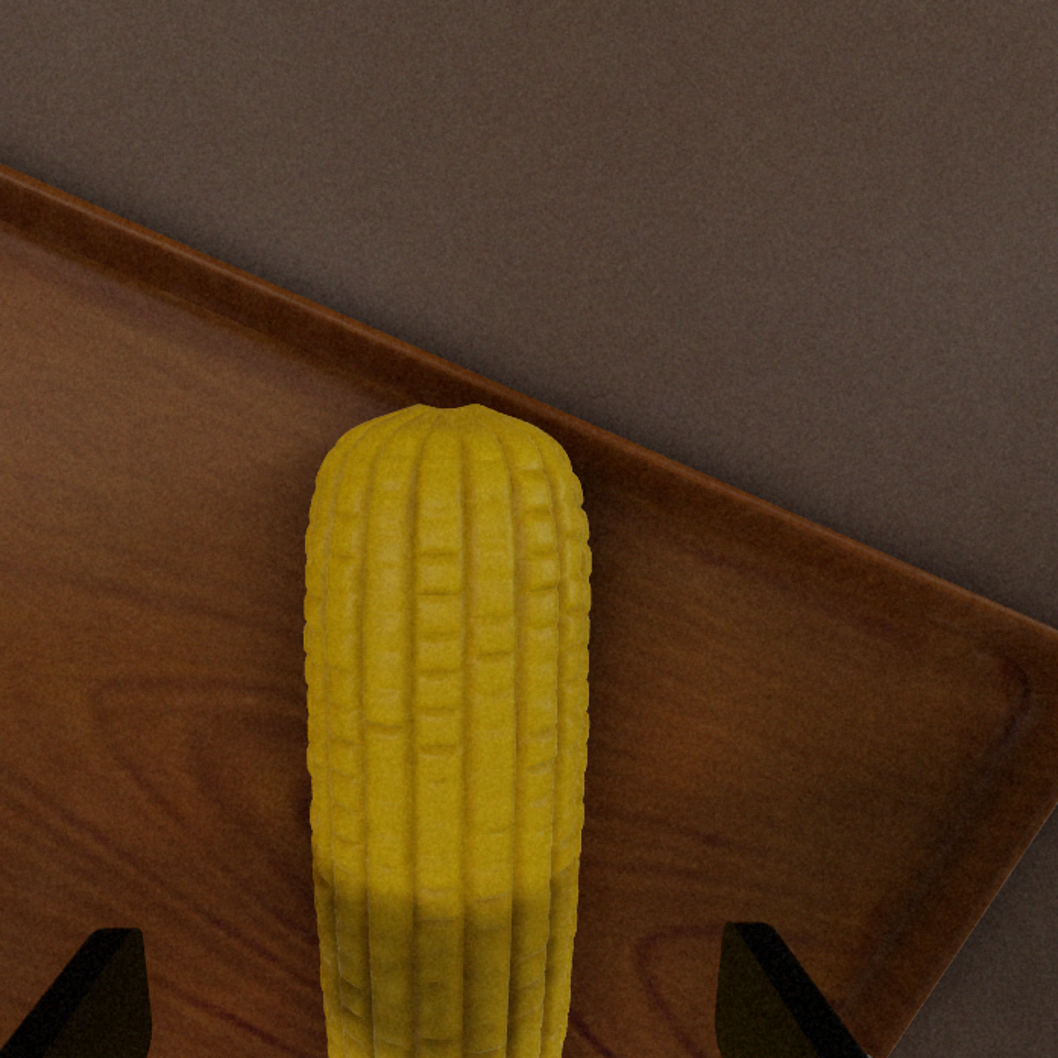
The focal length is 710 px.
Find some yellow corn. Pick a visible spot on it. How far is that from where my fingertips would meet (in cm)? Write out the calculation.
Where the fingertips would meet: pixel (434, 930), depth ~ 11.9 cm
Yellow corn: pixel (413, 837), depth ~ 11.4 cm
Forward = object depth - fingertip depth = 11.4 - 11.9 = -0.5 cm
Right of the fingertips ~ -0.3 cm
Down from the fingertips ~ -1.6 cm
Straight-line distance = sqrt(forward**2 + right**2 + down**2) = sqrt((-0.5)**2 + (-0.3)**2 + (-1.6)**2) = 1.7 cm
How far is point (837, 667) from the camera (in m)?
0.16
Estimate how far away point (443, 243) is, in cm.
14.4
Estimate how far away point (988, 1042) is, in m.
0.19
